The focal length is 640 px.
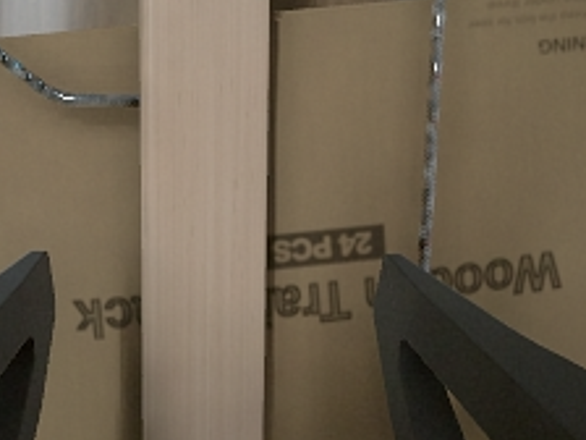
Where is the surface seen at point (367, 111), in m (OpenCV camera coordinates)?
(0.017, -0.026, 0.154)

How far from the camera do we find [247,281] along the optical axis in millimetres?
143

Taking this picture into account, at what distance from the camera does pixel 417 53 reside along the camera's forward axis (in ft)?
0.504

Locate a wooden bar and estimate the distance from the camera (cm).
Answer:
(218,299), 14.3 cm

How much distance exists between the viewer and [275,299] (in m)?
0.160

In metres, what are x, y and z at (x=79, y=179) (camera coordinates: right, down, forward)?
(-0.051, -0.010, 0.146)

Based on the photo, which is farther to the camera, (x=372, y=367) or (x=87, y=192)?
(x=372, y=367)

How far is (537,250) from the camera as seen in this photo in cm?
16.8

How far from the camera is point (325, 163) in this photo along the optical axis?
0.509 ft

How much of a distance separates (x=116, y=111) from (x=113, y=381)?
67mm

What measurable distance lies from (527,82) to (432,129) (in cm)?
3.0

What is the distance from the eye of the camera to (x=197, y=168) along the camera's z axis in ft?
0.447

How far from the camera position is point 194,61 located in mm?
132

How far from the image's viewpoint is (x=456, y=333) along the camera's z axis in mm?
86

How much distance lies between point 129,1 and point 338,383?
0.136m

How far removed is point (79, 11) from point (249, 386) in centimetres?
13.4
